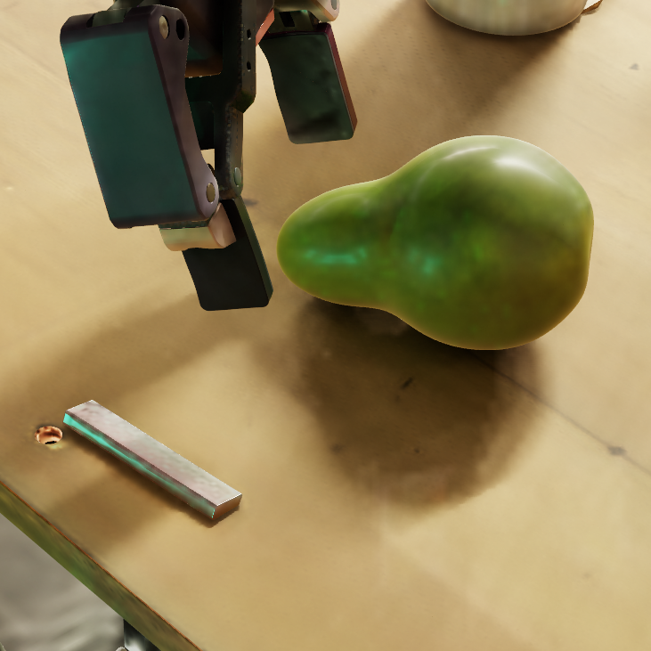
What is the depth value of the green avocado at <498, 272>, in centimeters? Tell me briefly. Answer: Depth: 70.2cm.
Would you say the spot at pixel <525, 523> lies more than 100cm from where the camera is? Yes or no? Answer: no
Depth to the small flat strip at <185, 480>, please. In centimeters, please. Tell me briefly. Answer: The camera is 68.2cm from the small flat strip at <185, 480>.
Depth to the spot at pixel <551, 325>, please. In centimeters, please. Tell me briefly. Answer: About 72.3cm from the camera.
